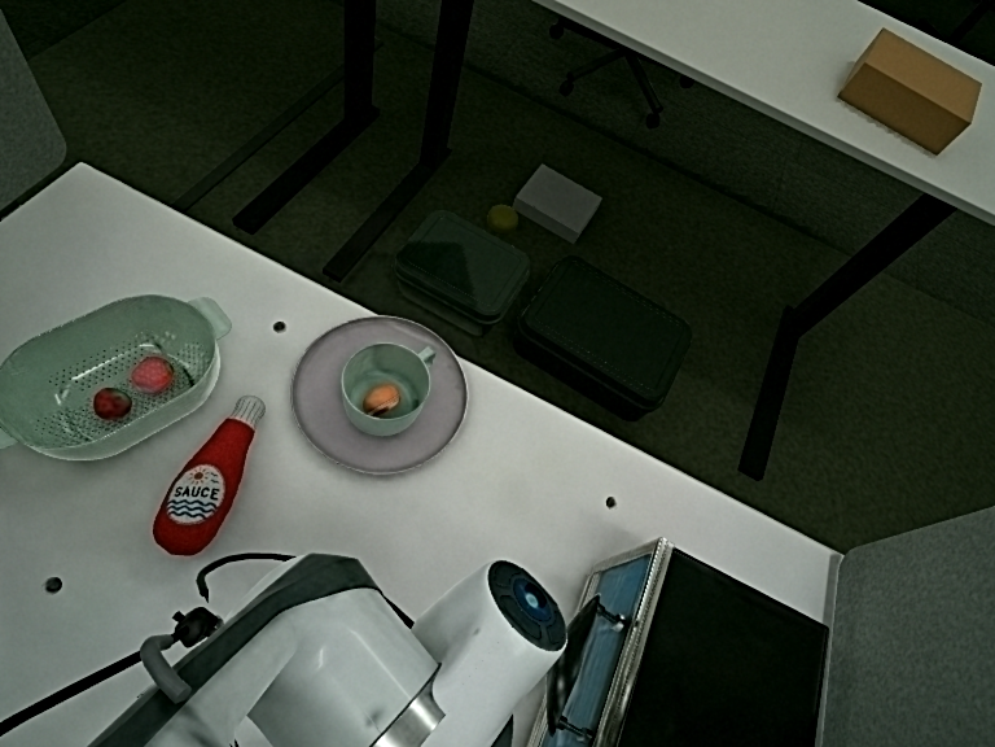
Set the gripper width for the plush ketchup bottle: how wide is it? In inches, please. 2.8 in
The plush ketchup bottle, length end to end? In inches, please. 8.9 in
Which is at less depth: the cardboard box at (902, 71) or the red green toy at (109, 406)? the red green toy
